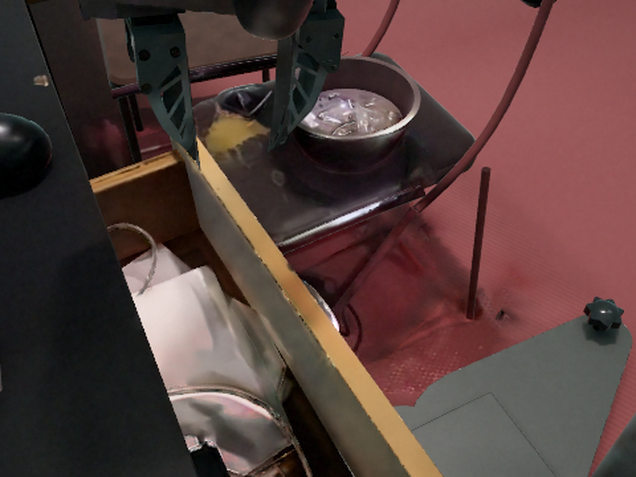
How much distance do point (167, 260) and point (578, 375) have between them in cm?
83.0

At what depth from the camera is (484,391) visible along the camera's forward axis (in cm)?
113.0

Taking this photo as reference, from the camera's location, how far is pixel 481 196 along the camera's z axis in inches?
43.30

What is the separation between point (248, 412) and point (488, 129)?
0.689m

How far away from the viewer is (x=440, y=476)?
0.361 m

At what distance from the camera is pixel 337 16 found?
1.132 feet

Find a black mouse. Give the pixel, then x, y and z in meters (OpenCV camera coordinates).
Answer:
[12, 157], at (-0.184, -0.049, 0.397)

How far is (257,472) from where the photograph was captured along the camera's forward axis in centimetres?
45.0

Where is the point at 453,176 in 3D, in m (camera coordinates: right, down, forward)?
(0.210, -0.095, 1.040)

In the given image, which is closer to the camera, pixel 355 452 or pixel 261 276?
pixel 355 452

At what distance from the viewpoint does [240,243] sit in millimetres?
502

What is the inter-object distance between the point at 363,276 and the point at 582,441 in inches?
17.00

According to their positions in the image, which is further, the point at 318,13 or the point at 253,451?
the point at 253,451

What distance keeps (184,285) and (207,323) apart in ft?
0.164

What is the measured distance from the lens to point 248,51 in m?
1.265

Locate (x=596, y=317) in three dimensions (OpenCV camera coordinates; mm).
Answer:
(482, 136, 1170)

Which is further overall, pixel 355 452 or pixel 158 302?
pixel 158 302

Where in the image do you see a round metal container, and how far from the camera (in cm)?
(362, 68), 106.0 cm

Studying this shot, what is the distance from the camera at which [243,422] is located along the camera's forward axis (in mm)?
471
